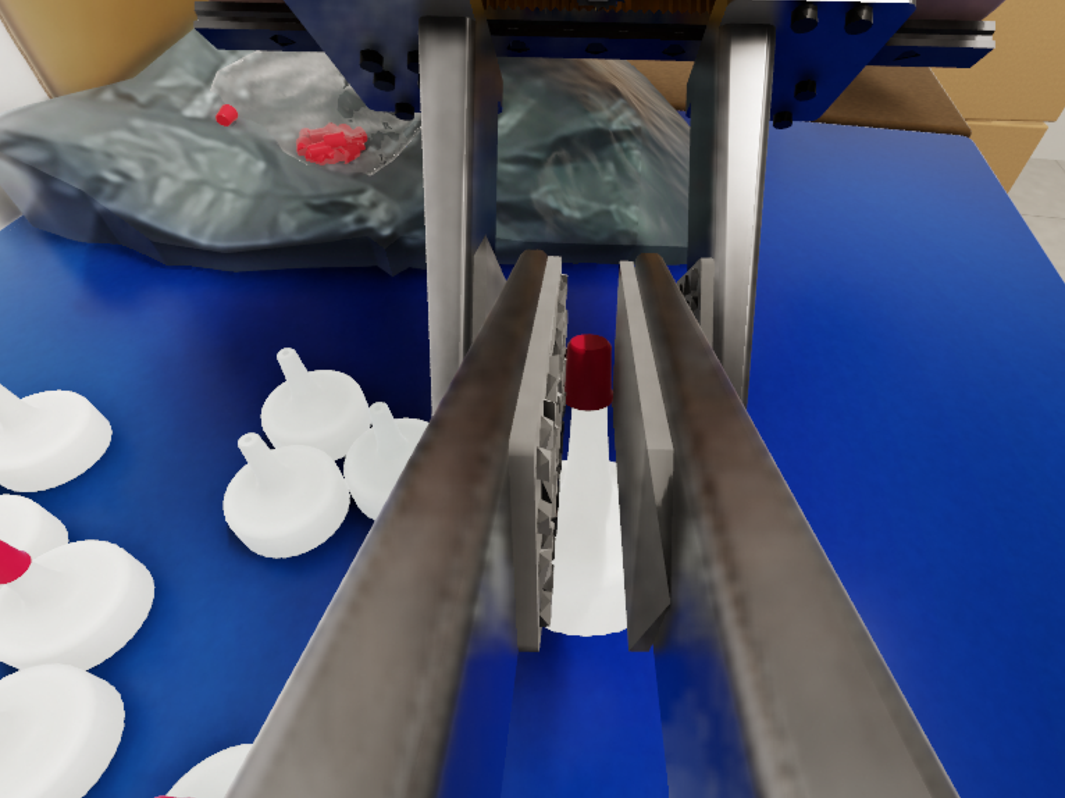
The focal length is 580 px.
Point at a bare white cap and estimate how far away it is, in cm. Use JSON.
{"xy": [285, 483], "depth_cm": 17.0}
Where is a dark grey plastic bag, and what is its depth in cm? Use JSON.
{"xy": [110, 139], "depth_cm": 27.0}
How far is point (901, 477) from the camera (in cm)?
19.9
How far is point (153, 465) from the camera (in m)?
0.195
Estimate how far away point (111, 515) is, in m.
0.183
